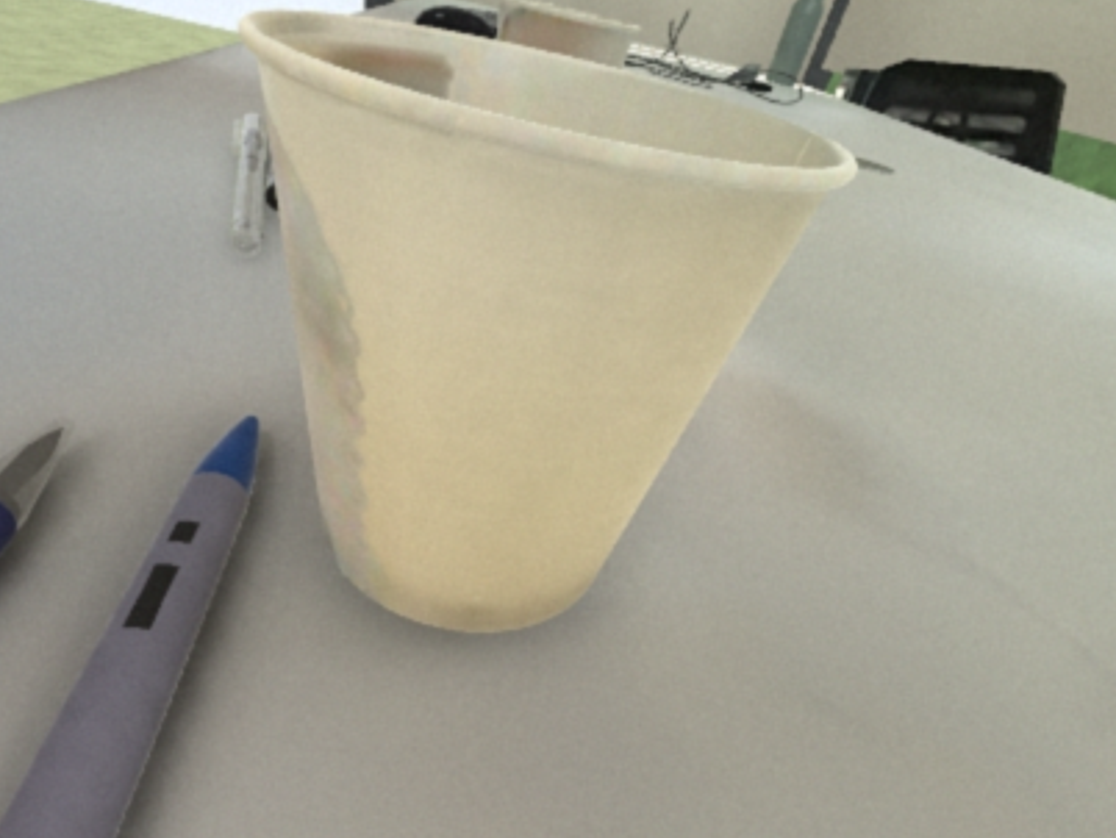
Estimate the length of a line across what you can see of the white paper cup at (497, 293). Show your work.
True size ~ 9.2 cm
Edge pixels: (416, 621), (558, 53)
Size in pixels = sqrt((558 - 416)**2 + (621 - 53)**2) = 585 px
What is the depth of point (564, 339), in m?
0.061
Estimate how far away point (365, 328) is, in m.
0.066
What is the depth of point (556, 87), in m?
0.104
